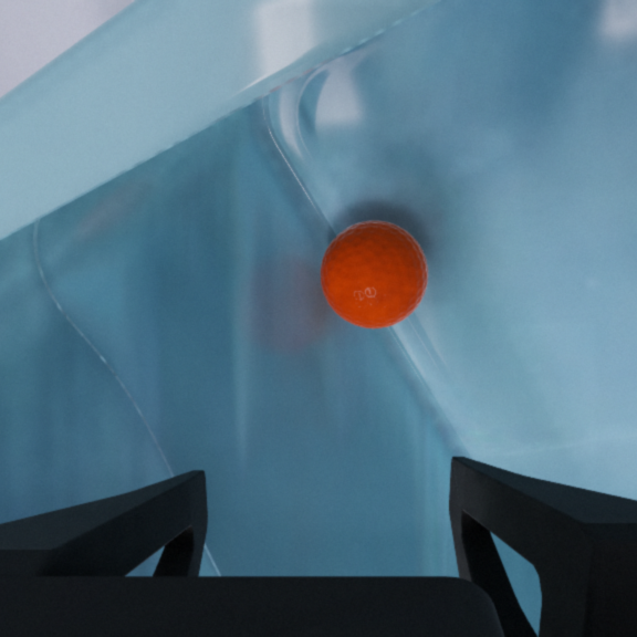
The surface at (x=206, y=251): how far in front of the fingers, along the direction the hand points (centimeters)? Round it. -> about 9 cm
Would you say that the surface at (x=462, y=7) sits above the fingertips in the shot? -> yes
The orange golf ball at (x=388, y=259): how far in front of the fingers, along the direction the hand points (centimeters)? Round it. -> about 11 cm
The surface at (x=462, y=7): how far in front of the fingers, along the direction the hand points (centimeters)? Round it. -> about 10 cm
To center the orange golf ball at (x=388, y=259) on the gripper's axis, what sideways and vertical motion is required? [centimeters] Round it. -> 2 cm to the right, 3 cm up
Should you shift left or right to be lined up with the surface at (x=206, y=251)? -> left
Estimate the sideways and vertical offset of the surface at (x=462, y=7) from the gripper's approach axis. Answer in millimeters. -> 43 mm to the right, 118 mm up
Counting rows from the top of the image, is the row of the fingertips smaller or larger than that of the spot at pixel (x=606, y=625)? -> smaller
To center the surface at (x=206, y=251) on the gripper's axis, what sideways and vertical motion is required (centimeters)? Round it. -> 4 cm to the left, 4 cm up
